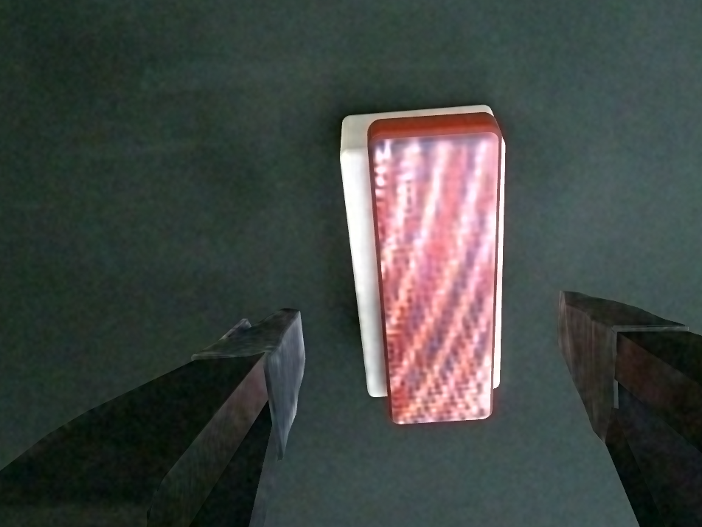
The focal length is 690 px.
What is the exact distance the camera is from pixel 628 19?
0.473ft

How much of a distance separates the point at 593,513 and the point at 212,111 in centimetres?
18.5

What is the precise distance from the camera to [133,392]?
101 millimetres

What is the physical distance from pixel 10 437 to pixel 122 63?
12.9 centimetres

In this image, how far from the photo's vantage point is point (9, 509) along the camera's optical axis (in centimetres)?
7.2

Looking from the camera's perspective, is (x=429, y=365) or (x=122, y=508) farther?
(x=429, y=365)

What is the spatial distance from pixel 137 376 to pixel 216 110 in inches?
3.42

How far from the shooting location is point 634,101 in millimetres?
154

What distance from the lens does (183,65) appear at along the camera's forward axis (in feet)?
0.498

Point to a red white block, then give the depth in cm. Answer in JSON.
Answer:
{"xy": [408, 265], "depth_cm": 14.3}

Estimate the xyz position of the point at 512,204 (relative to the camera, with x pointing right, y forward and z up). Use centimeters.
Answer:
(4.0, 17.0, 1.5)

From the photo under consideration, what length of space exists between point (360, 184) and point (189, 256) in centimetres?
5.8

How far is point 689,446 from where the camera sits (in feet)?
0.368

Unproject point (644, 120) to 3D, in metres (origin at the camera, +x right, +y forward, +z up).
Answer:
(0.068, 0.157, 0.033)

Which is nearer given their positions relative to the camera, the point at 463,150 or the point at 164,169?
the point at 463,150

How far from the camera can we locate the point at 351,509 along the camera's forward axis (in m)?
0.236

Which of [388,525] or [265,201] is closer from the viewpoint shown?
[265,201]

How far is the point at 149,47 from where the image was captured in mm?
150
